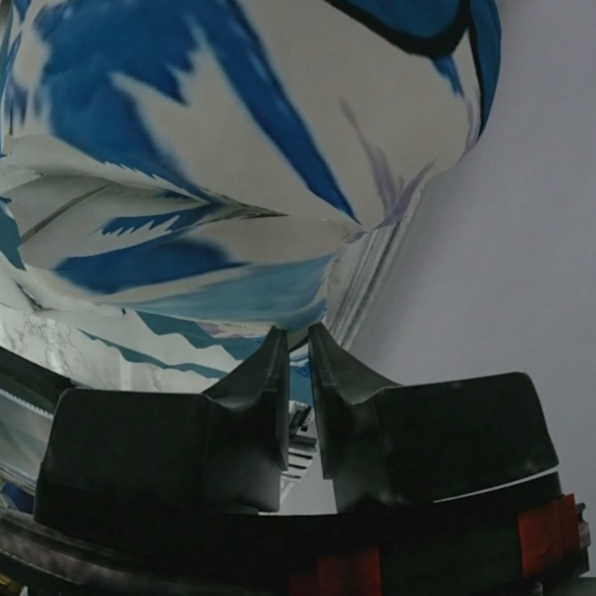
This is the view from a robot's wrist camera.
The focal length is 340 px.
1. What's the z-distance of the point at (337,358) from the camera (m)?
0.096 metres
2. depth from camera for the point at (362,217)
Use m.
0.097 metres
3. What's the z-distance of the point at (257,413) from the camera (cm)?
6.7 centimetres
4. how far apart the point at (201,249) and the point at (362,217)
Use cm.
4.7 centimetres
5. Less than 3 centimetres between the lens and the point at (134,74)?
nope
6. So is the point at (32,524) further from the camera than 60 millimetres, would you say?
nope
